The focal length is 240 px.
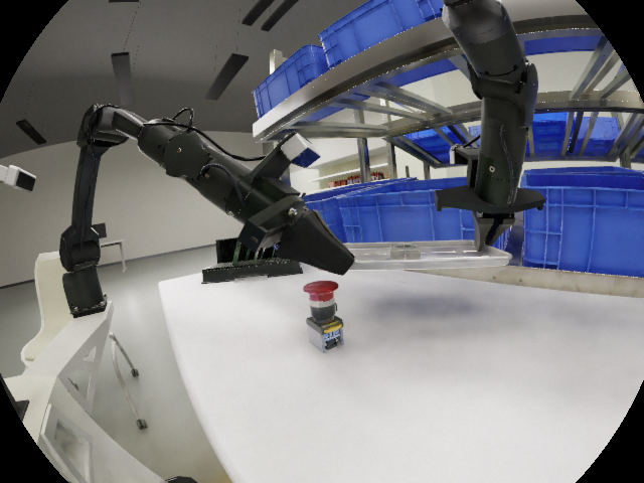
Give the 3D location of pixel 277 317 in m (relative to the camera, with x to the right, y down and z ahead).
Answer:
(-0.069, 0.117, 0.356)

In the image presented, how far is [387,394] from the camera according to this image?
0.174m

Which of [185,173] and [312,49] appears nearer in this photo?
[185,173]

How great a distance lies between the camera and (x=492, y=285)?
36.7 cm

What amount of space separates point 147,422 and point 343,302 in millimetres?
1225

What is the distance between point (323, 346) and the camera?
9.88 inches

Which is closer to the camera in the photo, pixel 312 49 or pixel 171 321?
pixel 171 321

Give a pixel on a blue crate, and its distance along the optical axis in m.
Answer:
(290, 77), 0.724 m

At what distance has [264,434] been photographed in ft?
0.454

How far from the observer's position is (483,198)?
23.9cm

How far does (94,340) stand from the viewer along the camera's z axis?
0.981 ft

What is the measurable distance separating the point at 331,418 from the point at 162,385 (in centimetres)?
146.0

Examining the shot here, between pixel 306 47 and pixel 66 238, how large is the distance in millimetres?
858

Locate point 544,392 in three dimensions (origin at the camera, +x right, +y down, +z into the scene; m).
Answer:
(0.190, 0.129, 0.112)

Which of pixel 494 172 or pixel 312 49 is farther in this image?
pixel 312 49

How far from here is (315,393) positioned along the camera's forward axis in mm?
186

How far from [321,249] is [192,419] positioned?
1.191m

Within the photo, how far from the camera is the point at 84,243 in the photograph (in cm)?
34.1
